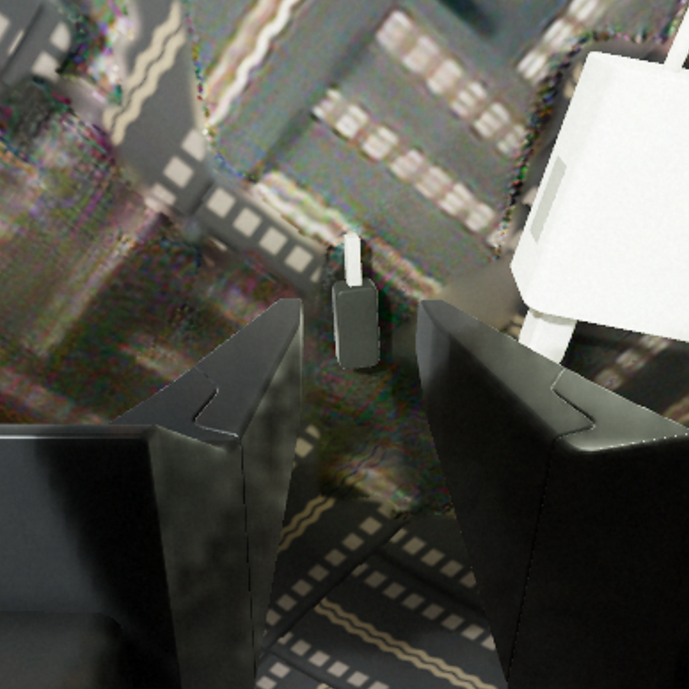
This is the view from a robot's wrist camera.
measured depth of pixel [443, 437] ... 97 mm
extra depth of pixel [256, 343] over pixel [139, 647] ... 39 mm
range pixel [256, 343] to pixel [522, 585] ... 44 mm
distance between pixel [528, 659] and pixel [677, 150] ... 95 mm
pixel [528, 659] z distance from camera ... 74 mm
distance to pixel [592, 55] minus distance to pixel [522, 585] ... 50 mm
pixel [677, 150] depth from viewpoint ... 116 mm
